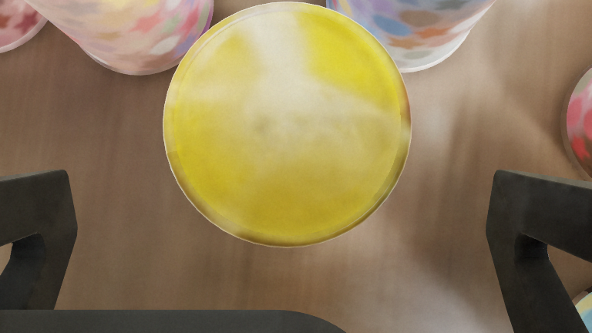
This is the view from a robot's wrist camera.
TCP line-up move for the point at [271, 124]: Left by 3 mm; up by 2 mm.
end effector tip to the point at [262, 42] distance: 51 mm.
jaw tips to the point at [271, 124] forward along the gripper's pointing direction: 34 mm.
